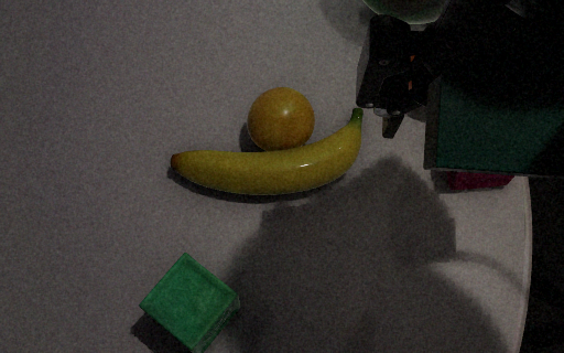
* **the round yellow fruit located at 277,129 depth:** 50.6 cm
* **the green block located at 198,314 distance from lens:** 44.2 cm
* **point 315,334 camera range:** 49.1 cm
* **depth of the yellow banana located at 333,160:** 51.4 cm
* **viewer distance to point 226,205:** 53.2 cm
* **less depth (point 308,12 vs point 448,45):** point 448,45
